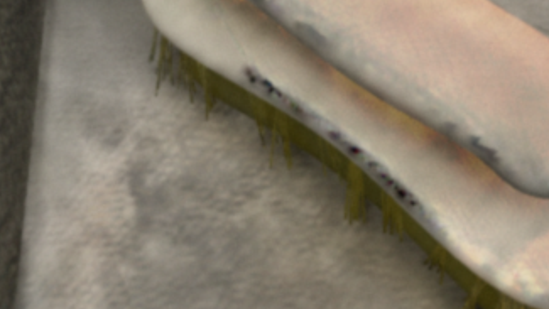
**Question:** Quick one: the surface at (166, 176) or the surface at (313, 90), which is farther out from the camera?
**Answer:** The surface at (166, 176)

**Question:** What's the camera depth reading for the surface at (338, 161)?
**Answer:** 19.8 centimeters

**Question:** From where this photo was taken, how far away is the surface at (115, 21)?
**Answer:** 25.0 centimeters

